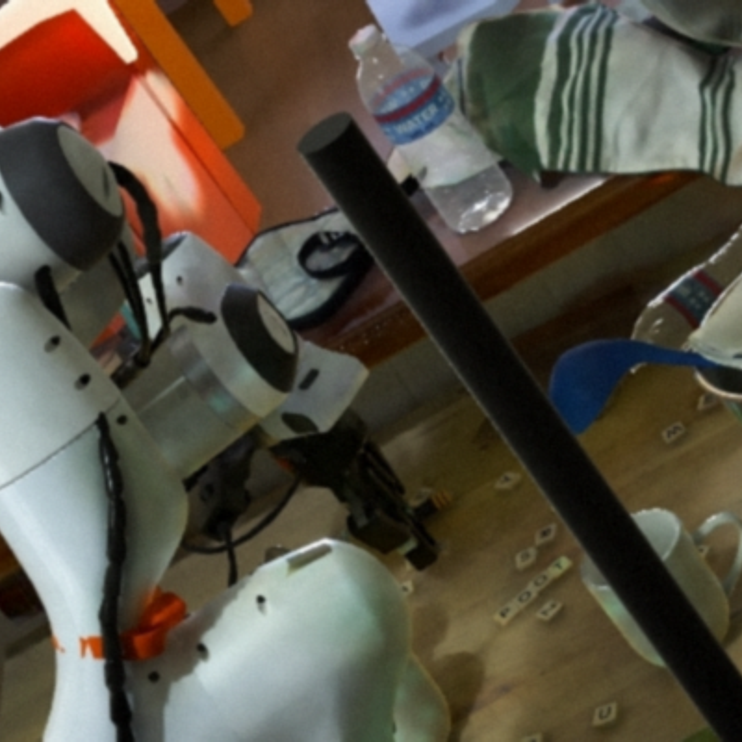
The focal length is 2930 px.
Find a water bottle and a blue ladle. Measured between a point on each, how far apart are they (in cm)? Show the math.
Water bottle: at (383, 82), depth ≈ 246.2 cm
Blue ladle: at (585, 370), depth ≈ 223.0 cm
Offset across the image ≈ 29.2 cm
Depth offset = 246.2 − 223.0 = 23.2 cm
Straight-line distance = √(offset across the image² + depth offset²) = √(29.2² + 23.2²) = 37.3 cm
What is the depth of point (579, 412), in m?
2.226
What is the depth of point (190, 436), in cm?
220.1
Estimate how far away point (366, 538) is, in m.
2.352
